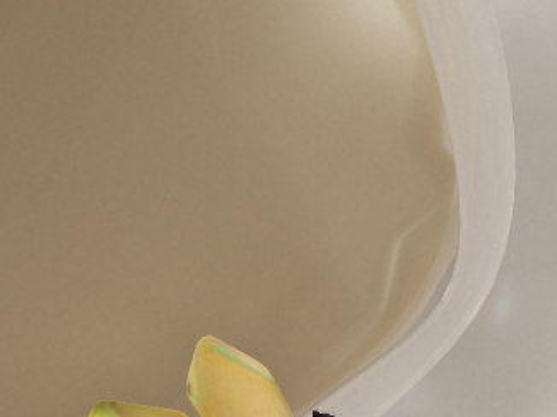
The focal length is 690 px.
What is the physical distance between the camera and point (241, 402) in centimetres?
12.5

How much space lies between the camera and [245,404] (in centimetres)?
12.5

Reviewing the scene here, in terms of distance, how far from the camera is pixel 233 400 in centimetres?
12.5

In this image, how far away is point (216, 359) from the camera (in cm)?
12.3

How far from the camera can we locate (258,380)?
0.415 ft

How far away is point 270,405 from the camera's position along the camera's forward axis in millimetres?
127

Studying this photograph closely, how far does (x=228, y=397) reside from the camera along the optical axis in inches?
4.89
